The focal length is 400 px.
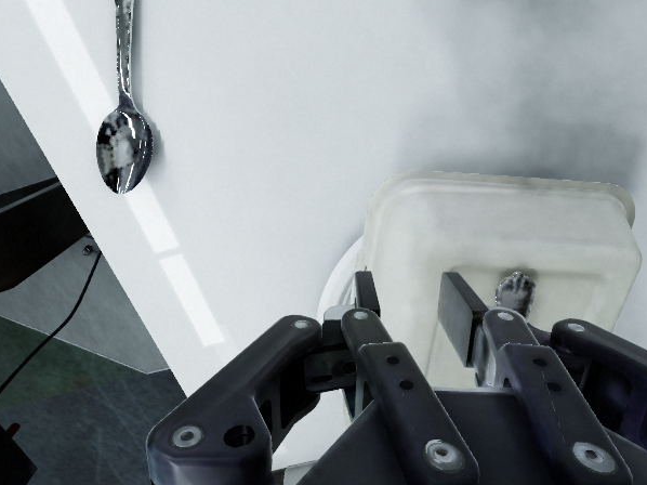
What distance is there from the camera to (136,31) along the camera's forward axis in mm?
240

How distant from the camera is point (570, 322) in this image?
0.120m

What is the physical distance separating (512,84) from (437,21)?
0.062m

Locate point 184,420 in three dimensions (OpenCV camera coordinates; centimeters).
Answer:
(-2.8, 3.6, 8.1)

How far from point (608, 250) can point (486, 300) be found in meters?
0.061

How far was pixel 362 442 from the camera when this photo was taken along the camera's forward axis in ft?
0.260

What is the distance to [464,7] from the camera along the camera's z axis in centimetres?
23.3

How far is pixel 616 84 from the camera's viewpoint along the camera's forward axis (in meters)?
0.250

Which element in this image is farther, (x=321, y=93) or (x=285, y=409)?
(x=321, y=93)

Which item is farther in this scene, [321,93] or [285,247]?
[285,247]

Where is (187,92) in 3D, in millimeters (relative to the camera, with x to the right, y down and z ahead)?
(-87, -96, 254)

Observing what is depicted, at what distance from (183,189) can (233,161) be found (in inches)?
1.66

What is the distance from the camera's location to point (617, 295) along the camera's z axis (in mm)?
200

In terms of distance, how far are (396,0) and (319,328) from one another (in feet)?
0.678

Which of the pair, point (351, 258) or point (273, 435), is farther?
point (351, 258)

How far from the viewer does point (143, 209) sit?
28.7 cm

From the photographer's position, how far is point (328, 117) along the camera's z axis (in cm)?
26.0

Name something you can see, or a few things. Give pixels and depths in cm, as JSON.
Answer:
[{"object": "metal spoon", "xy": [121, 170], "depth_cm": 26.5}]
